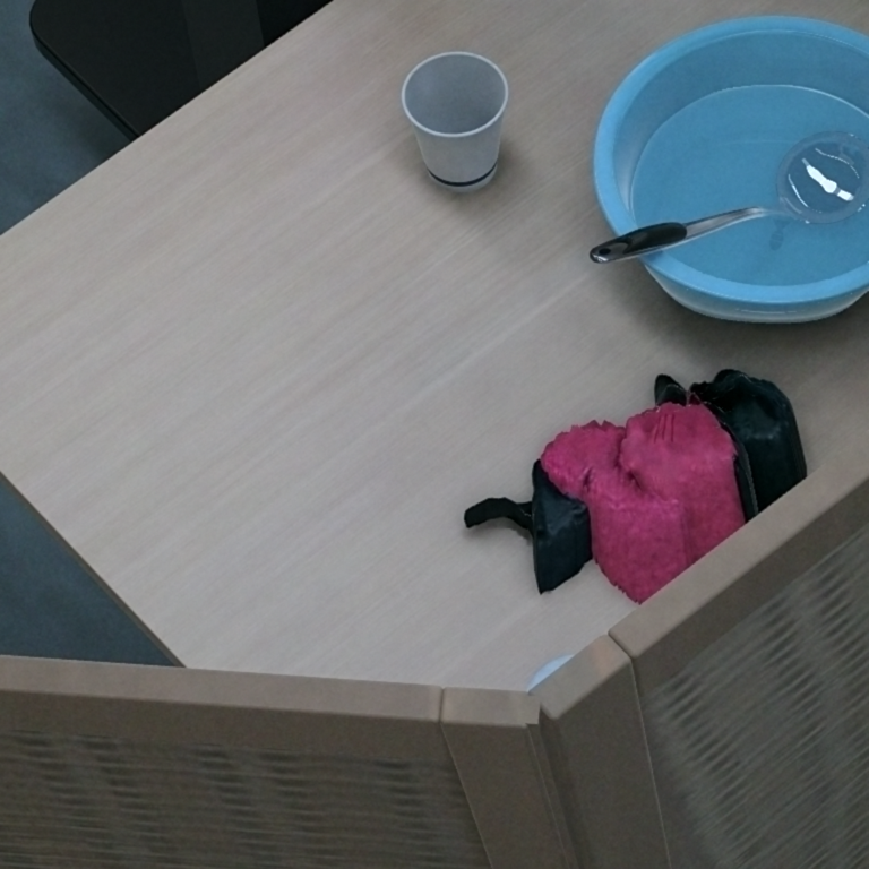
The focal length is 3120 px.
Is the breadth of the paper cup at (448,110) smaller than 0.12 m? Yes.
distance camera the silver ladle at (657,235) ~2.20 m.
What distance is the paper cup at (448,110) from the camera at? ~2.38 m.
